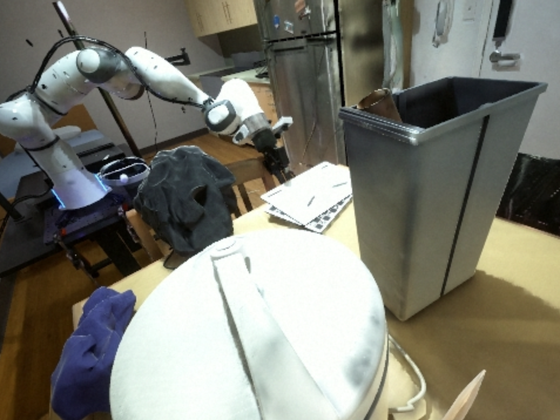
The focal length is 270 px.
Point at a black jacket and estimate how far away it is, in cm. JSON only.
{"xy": [201, 185], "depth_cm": 75.4}
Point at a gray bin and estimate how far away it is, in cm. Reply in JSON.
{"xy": [400, 185], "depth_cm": 33.4}
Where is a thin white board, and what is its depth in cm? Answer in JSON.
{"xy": [289, 197], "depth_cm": 84.1}
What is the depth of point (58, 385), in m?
0.389
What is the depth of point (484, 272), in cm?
55.3
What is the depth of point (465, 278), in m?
0.535
